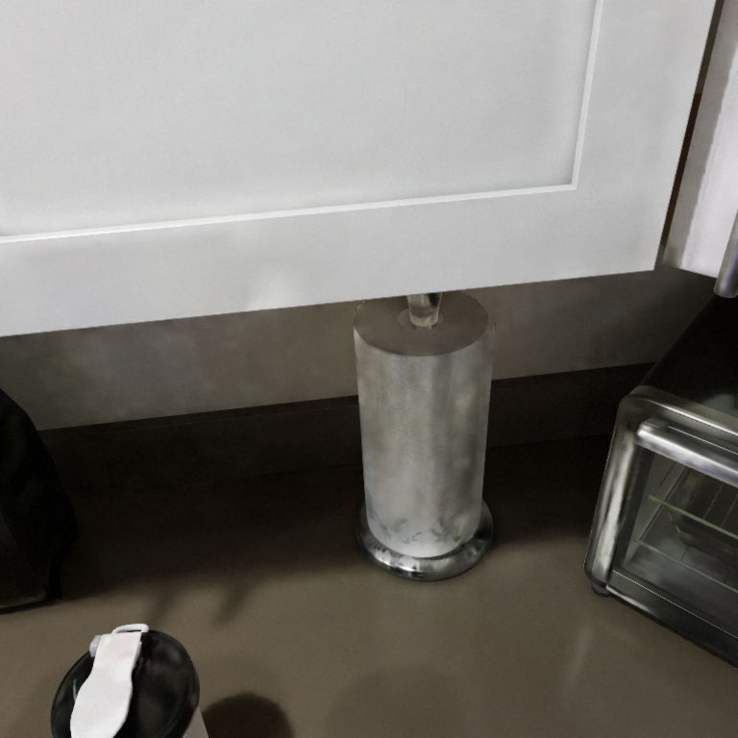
Taking depth into account, what's the distance between the surface at (540, 238) and the surface at (242, 194) in inches? Roughly is fine. Reply in plain English.
About 7 inches, straight-line.
Give me the difference in range between the surface at (540, 238) and the surface at (180, 68), the first being farther. Measure in inches. Roughly is fine. Reply in plain English.
3 inches behind.
Depth of the surface at (242, 194) from the viewer in inches? Roughly is fine. Reply in plain English.
Depth: 14 inches.
Figure out the depth difference between the surface at (698, 103) and the closer surface at (92, 1)
Measure in inches. Roughly is fine. Reply in plain English.
Around 14 inches, I think.
the depth at the paper towel roll at pixel (425, 412) in inches? Roughly is fine. Reply in plain English.
Roughly 24 inches.
Along the viewing direction, how far away is the surface at (197, 221) in inches? Roughly is fine. Reply in plain English.
Somewhere near 14 inches.
Please tell me the depth of the surface at (610, 394) as seen from the camera. Measure in inches. Roughly is fine. Reply in plain English.
That's 35 inches.
